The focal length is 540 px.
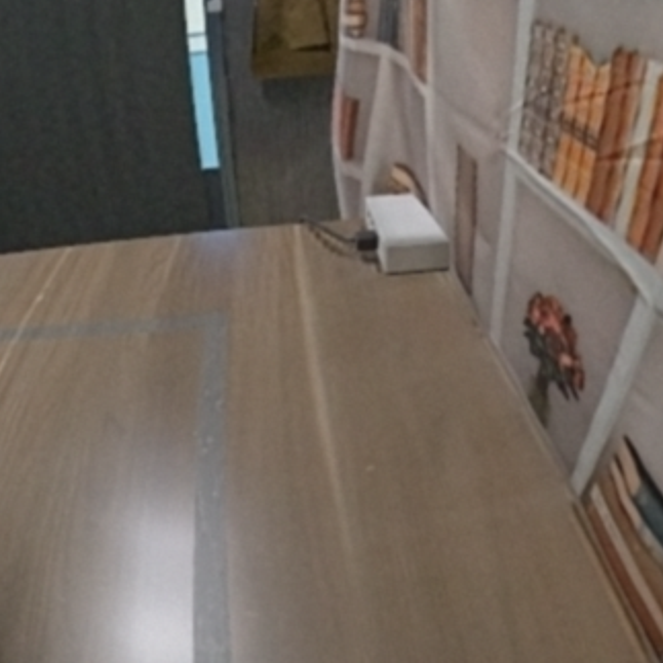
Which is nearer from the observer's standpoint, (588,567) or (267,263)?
(588,567)

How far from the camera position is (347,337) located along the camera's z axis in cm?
53.2

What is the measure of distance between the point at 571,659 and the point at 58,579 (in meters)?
0.34

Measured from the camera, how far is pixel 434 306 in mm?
569

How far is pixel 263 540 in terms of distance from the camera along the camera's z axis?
1.149 feet

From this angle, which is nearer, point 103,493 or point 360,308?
point 103,493

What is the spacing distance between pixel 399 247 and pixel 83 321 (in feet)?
1.22

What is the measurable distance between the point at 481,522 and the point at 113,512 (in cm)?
26.7

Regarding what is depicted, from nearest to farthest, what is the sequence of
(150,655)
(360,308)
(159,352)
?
(150,655)
(159,352)
(360,308)

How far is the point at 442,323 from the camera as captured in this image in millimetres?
544

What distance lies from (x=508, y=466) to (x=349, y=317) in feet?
0.78

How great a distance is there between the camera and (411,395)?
462 millimetres

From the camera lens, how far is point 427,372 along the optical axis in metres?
0.48

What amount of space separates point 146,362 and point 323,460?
0.700ft

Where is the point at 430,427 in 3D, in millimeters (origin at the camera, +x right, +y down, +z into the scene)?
(80, 80, 430)

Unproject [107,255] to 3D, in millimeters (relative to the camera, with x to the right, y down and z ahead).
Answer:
(-310, -100, 692)

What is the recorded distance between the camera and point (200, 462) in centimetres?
40.7

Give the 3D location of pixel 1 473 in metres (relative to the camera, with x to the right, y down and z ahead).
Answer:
(-0.281, 0.127, 0.389)

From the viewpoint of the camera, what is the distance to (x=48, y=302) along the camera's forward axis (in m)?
0.60

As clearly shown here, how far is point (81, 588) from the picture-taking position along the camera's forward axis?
31.3 cm

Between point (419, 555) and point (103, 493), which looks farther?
point (103, 493)

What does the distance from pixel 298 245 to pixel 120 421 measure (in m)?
0.35

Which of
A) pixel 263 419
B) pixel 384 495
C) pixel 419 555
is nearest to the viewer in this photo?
pixel 419 555
